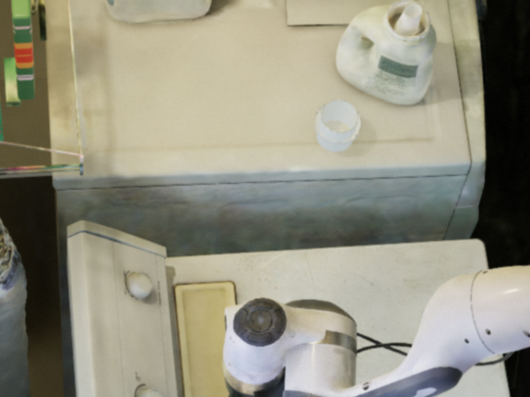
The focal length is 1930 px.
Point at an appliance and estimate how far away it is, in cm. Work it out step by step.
Location: (466, 48)
Opposite edges: (469, 39), (470, 208)
Size in pixels = √((470 − 469)² + (208 − 39)²) = 169 px
True size ≈ 27.2 cm
Depth = focal length × true size / size in pixels = 1930 × 27.2 / 169 = 310.6 cm
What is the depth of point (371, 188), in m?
3.052
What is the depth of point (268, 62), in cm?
304.9
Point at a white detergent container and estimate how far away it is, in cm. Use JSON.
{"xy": [376, 68], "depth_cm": 296.7}
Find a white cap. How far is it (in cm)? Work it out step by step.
Location: (343, 126)
Opposite edges: (318, 142), (354, 107)
Size in pixels = √((354 − 318)² + (142 − 107)²) = 50 px
True size ≈ 8.0 cm
Depth = focal length × true size / size in pixels = 1930 × 8.0 / 50 = 308.8 cm
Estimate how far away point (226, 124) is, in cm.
299.6
